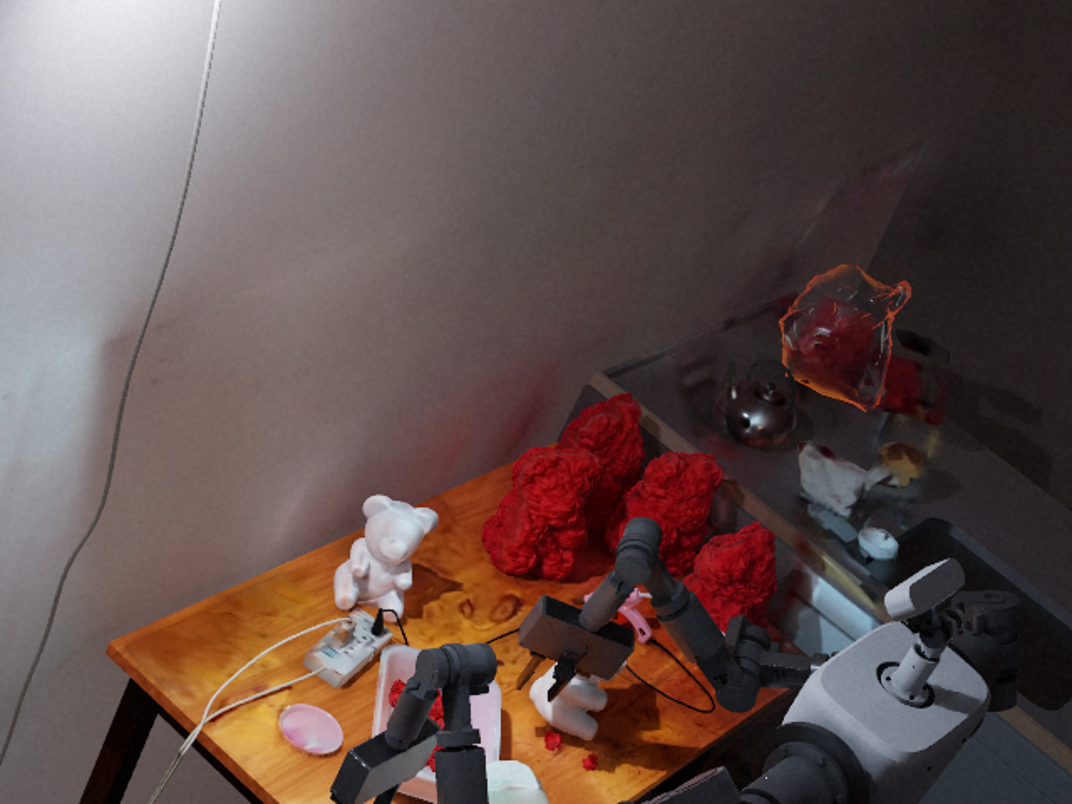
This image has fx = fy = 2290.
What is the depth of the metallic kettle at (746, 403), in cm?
461.0
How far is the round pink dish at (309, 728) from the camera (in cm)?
360.3
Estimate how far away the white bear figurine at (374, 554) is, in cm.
380.5
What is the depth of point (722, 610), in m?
4.078
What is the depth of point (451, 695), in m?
3.176
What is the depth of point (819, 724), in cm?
312.9
